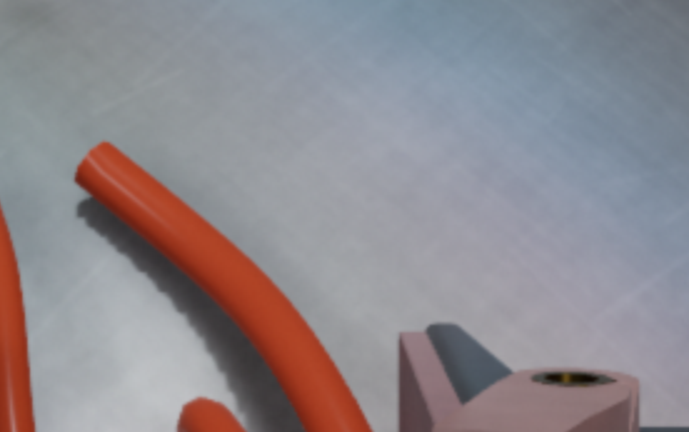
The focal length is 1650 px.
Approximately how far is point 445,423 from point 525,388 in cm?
1.4

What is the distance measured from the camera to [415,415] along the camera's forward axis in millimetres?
159

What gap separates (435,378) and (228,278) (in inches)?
2.00

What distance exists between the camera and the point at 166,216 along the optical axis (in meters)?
0.21

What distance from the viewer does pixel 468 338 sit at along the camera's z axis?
0.580 feet

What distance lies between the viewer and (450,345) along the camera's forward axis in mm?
172

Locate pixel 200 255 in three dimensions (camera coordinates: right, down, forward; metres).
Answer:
(-0.018, 0.005, 0.205)

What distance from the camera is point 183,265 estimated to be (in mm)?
207

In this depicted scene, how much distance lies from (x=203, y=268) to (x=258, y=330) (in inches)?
0.50

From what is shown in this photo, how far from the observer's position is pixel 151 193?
210mm

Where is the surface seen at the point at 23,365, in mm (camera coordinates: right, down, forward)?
(-37, 17, 189)

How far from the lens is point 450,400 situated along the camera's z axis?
146 millimetres

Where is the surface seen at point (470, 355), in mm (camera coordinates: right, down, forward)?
(12, 14, 165)

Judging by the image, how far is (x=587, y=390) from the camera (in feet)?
0.39

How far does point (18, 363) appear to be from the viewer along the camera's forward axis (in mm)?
188
